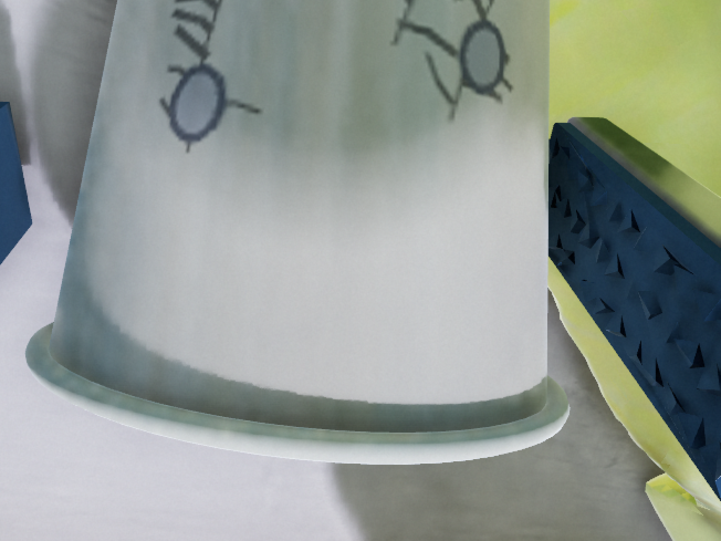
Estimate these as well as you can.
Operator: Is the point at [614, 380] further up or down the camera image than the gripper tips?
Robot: down
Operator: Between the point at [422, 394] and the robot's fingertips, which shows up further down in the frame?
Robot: the point at [422, 394]
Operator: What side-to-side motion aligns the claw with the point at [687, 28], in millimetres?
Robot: right 61
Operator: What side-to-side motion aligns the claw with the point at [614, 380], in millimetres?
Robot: right 77
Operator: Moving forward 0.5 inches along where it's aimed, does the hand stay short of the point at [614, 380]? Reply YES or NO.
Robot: YES
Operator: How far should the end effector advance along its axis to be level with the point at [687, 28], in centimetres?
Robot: 0.8
